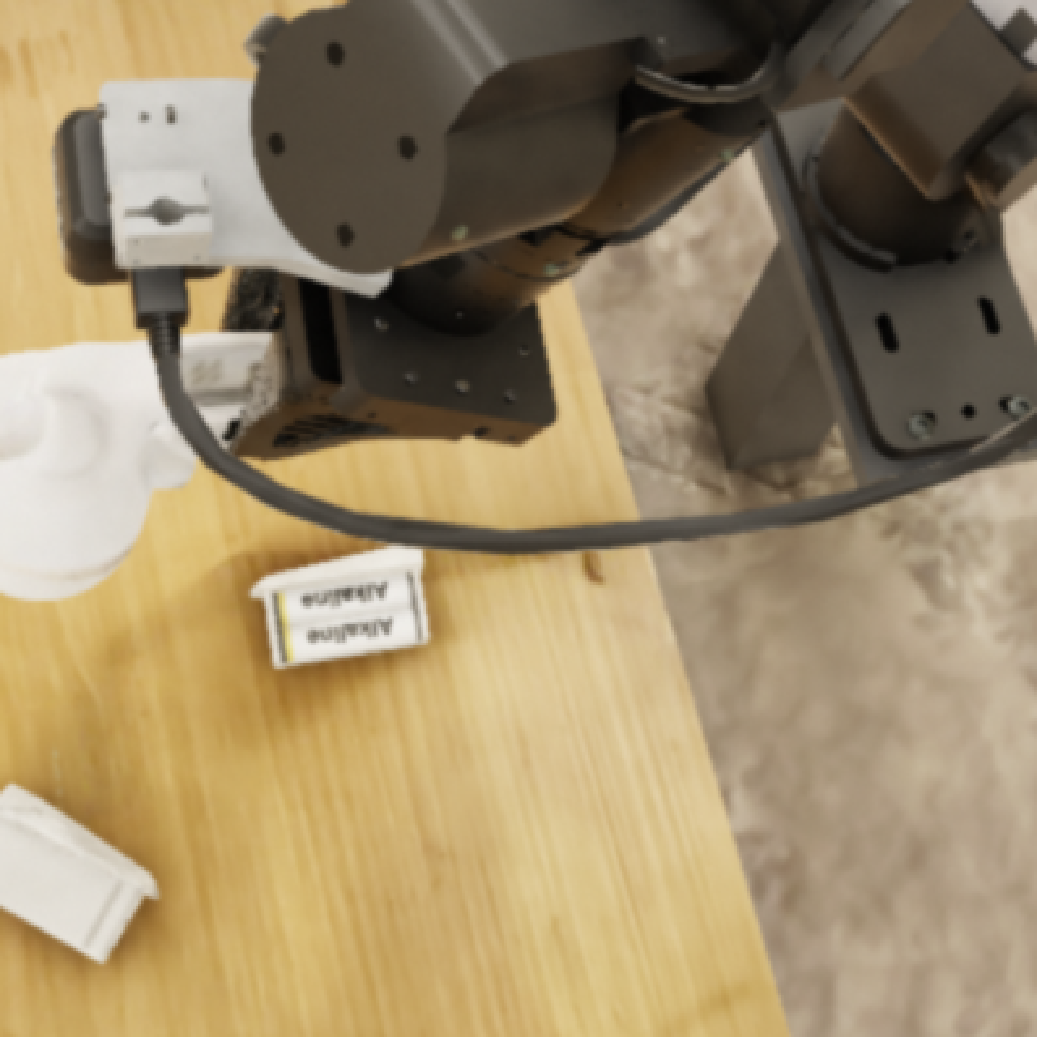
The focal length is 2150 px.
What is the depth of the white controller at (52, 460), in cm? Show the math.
Real size ≈ 7.0 cm
Edge pixels: (7, 355), (104, 579)
Size in the image = √((104 − 7)² + (579 − 355)²) = 244 px
Distance = focal length × real size ÷ size in the image = 2150 × 7.0 ÷ 244 = 61.7 cm
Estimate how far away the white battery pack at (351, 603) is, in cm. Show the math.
Real size ≈ 5.0 cm
Edge pixels: (267, 618), (422, 592)
Size in the image = √((422 − 267)² + (618 − 592)²) = 157 px
Distance = focal length × real size ÷ size in the image = 2150 × 5.0 ÷ 157 = 68.5 cm
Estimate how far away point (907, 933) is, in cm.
89.9
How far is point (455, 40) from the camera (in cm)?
42.6
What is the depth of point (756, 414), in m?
0.919
